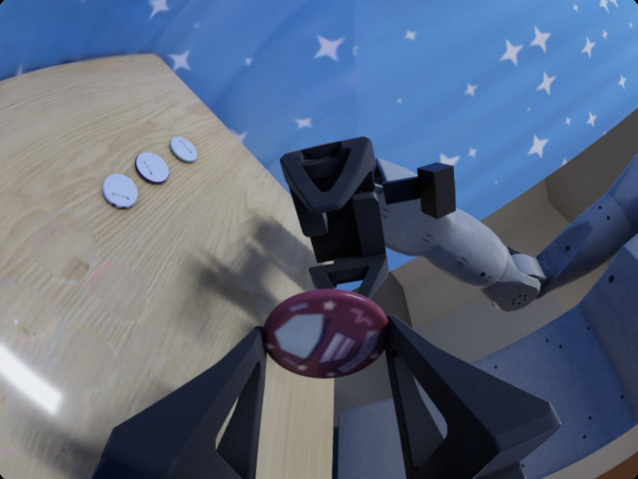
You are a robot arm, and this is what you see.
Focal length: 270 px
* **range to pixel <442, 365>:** 6 centimeters.
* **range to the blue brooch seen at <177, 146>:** 34 centimeters.
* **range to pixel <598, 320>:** 19 centimeters.
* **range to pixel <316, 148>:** 19 centimeters.
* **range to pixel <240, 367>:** 8 centimeters.
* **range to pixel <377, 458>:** 28 centimeters.
